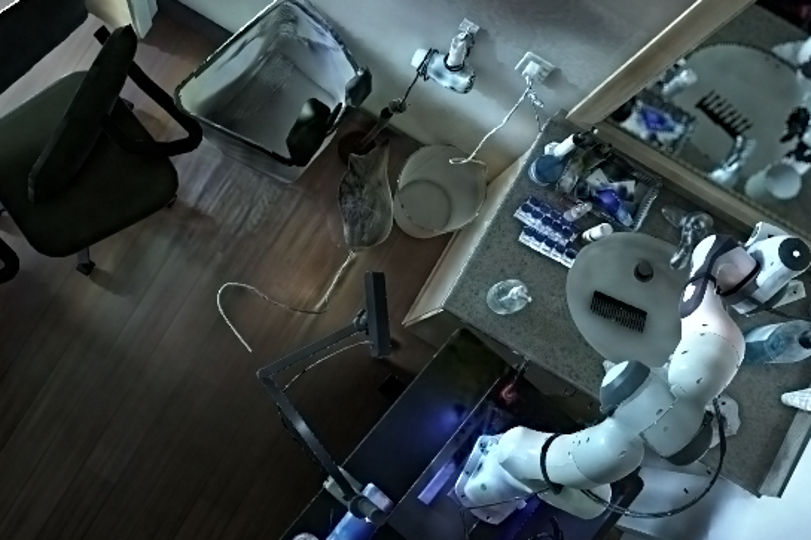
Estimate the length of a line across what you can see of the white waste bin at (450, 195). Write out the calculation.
Physical size ≈ 29.3 cm
Edges: (439, 142), (439, 234)
Apparent size = 234 - 142 = 92 px
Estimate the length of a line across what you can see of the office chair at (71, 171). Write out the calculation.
Physical size ≈ 57.1 cm
Edges: (13, 222), (164, 92)
Apparent size = √((164 - 13)² + (222 - 92)²) = 199 px
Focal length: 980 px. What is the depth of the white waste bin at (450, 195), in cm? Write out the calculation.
Depth = focal length × physical size / apparent size = 980 × 29.3 / 92 = 312.1 cm
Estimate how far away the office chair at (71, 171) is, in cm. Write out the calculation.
Depth = focal length × physical size / apparent size = 980 × 57.1 / 199 = 281.2 cm
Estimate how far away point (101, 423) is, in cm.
318.8
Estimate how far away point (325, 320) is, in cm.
326.9
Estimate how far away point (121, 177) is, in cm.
277.5
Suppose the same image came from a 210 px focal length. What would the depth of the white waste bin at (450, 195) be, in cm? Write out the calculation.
Depth = focal length × physical size / apparent size = 210 × 29.3 / 92 = 66.9 cm
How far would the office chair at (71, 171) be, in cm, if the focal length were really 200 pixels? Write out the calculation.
Depth = focal length × physical size / apparent size = 200 × 57.1 / 199 = 57.4 cm
